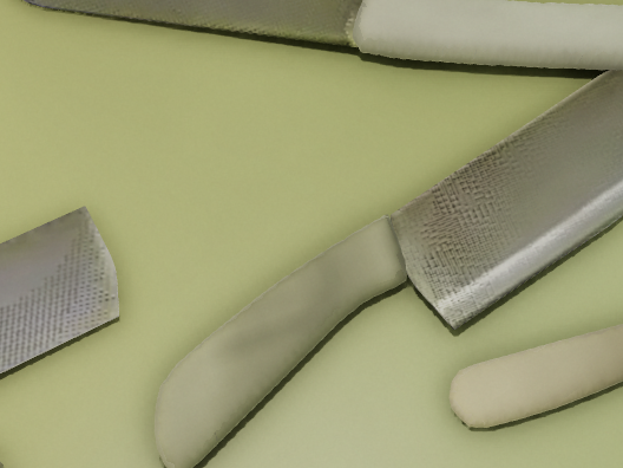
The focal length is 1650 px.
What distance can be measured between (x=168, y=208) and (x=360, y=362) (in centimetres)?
9.9

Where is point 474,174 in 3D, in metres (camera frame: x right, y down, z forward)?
(0.064, -0.023, 0.650)

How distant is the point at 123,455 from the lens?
0.62 meters

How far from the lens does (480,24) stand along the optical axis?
65.4 cm

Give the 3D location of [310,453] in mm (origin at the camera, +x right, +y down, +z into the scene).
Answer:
(0, 82, 620)

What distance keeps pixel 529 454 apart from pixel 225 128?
177 millimetres

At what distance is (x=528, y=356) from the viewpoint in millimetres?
620

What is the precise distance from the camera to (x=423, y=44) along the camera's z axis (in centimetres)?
65.5

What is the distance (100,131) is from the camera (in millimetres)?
666

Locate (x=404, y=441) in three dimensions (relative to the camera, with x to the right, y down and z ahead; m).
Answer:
(0.035, 0.078, 0.621)

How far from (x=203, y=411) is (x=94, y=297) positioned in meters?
0.07

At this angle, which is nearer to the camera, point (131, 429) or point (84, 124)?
point (131, 429)

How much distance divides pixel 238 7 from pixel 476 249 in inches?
5.56

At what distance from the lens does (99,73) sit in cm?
67.5

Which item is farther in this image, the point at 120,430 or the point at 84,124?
the point at 84,124

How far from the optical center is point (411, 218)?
25.29 inches

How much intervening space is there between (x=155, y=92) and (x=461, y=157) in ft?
0.42

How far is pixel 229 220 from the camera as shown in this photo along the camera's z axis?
65.3 cm

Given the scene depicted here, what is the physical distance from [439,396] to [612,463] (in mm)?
69

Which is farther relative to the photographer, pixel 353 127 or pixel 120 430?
pixel 353 127

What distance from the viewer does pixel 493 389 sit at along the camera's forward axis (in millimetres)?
615
